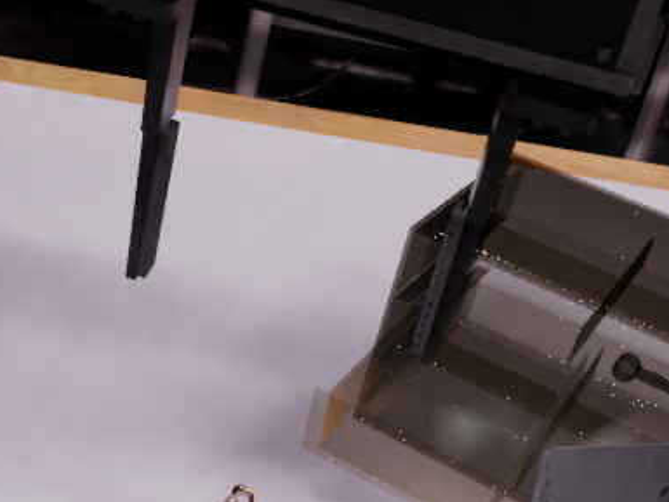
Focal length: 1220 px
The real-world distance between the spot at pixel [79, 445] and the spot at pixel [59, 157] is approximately 27.0 cm.
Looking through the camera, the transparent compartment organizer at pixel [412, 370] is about 53.2 cm away.
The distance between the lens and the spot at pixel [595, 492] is 18.7 cm.
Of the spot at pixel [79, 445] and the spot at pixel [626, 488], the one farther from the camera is the spot at pixel [79, 445].
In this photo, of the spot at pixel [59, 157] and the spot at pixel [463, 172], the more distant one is the spot at pixel [463, 172].
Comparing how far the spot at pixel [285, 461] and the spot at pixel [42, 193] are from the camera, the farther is the spot at pixel [42, 193].
